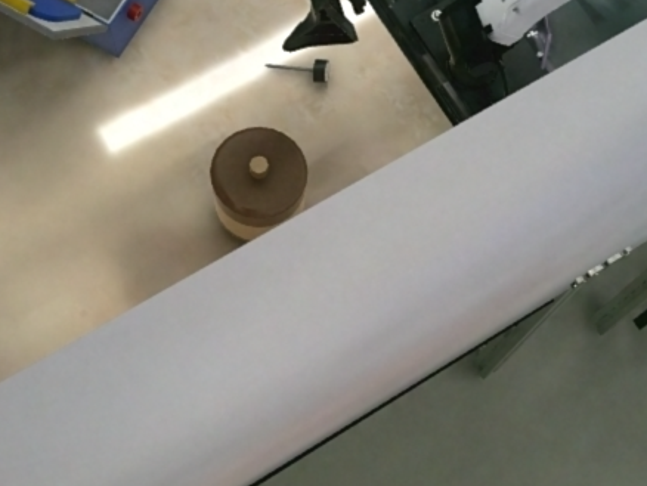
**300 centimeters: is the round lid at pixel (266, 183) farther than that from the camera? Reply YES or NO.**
NO.

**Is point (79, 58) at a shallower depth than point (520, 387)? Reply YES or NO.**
YES.

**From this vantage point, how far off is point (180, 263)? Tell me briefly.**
146 centimeters, roughly.

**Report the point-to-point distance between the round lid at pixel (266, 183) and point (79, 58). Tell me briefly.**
Estimated: 35 centimeters.

